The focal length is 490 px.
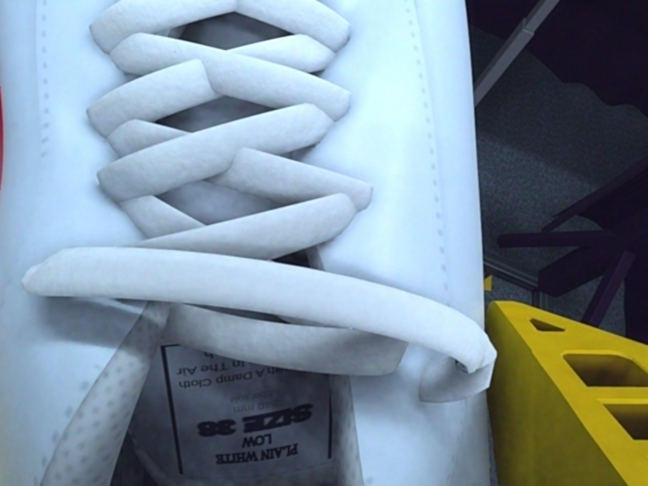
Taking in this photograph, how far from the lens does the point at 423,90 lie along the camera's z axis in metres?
0.08

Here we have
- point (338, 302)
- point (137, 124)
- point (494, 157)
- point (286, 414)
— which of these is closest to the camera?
point (338, 302)

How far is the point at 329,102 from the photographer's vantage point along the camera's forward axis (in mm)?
73

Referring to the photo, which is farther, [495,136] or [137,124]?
[495,136]

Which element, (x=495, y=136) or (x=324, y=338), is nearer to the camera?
(x=324, y=338)

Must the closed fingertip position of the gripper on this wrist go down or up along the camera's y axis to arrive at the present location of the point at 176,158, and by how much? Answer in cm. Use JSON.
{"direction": "up", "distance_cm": 2.5}

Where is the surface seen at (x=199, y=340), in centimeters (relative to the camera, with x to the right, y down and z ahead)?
(-1.6, 1.3, 6.4)

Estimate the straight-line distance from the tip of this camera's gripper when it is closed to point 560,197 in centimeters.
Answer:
190.0

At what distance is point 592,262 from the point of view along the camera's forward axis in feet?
4.32

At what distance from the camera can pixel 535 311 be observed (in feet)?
0.30

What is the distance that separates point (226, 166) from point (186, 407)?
53mm

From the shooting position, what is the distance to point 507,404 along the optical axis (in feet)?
0.29

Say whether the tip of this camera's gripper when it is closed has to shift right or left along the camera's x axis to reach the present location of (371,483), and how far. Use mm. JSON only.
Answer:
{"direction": "right", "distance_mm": 18}

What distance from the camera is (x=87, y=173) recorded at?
0.230 ft

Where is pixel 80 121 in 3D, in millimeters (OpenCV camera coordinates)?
(-37, -18, 75)

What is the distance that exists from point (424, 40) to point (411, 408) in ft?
0.20

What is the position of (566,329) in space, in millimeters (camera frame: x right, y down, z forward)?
(42, 15, 85)

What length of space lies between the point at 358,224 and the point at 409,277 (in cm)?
1.0

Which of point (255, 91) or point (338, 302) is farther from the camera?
point (255, 91)

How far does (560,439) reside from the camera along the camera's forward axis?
2.65 inches

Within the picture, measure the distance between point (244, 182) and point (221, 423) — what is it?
56 millimetres

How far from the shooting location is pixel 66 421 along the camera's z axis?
0.154ft

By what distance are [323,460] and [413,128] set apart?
2.99 inches

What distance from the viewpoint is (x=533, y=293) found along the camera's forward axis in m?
1.54

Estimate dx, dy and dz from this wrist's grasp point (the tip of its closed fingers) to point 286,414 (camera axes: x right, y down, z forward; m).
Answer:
(0.005, 0.020, 0.000)

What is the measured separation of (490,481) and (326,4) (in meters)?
1.40

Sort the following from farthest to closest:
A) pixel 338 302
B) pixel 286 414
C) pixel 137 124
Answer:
pixel 286 414 → pixel 137 124 → pixel 338 302
